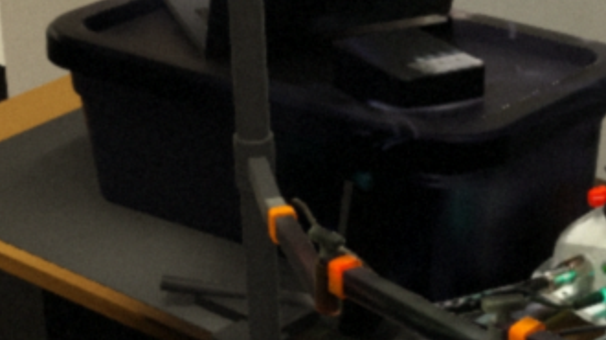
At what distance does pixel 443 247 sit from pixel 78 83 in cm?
53.2

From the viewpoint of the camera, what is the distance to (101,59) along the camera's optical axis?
2.875m

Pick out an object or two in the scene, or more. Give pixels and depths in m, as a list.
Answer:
- flat black box (384,72): 2.703 m

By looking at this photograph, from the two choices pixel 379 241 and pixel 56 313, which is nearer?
pixel 379 241

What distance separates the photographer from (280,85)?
2755 millimetres

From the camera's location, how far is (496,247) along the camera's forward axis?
8.997 ft

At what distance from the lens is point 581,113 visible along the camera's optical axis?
108.02 inches

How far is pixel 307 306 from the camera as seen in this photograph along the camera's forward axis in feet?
8.945

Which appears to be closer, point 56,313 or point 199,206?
point 199,206

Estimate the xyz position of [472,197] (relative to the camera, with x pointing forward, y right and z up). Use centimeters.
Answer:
(267.2, 18.6, -3.0)

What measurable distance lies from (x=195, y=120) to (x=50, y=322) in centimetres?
63.0

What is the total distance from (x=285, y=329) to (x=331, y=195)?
173mm

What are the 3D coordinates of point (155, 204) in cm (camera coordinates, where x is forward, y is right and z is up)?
(297.8, -18.0, -4.2)

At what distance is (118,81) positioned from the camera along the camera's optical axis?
112.94 inches

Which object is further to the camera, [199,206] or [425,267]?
[199,206]

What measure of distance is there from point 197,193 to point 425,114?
0.349 m

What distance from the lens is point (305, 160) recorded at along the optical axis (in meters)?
2.762

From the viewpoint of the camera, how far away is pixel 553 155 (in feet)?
9.123
